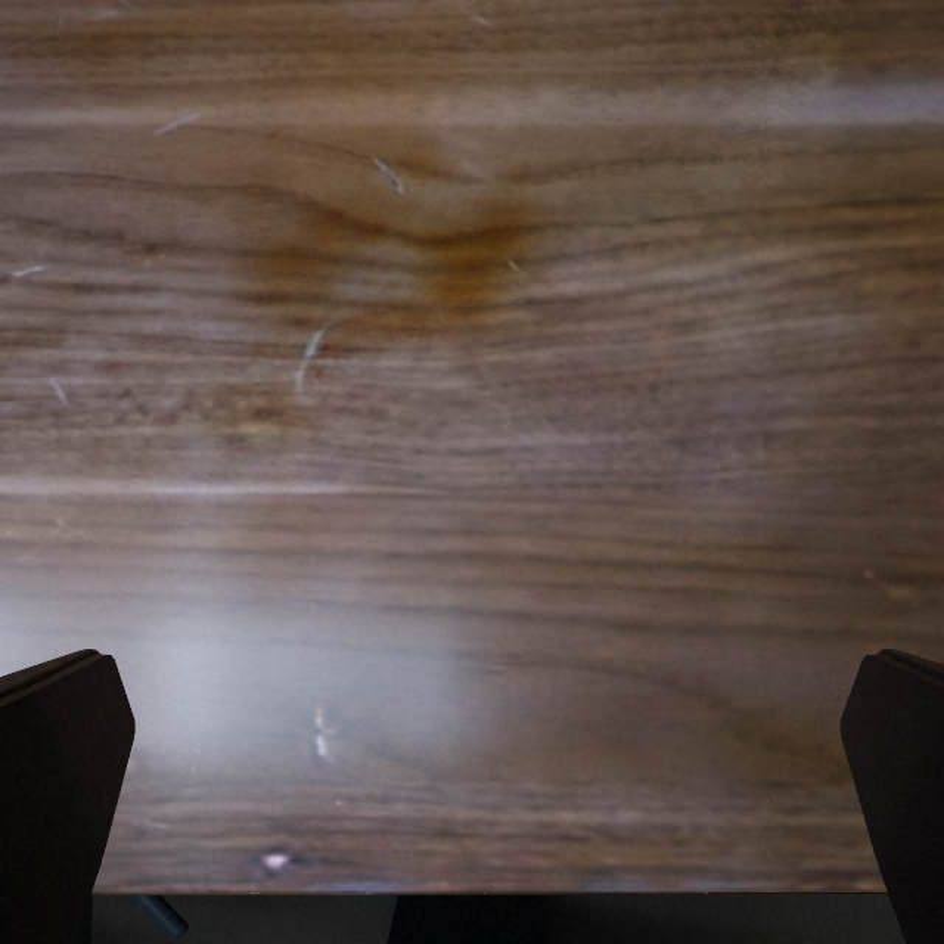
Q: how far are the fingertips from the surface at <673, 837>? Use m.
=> About 0.223 metres.
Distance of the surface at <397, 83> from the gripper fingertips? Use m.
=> About 0.260 metres.
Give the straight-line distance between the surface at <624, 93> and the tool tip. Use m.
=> About 0.261 metres.
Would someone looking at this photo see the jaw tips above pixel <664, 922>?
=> Yes.
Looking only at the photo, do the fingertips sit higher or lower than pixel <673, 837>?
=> Higher.
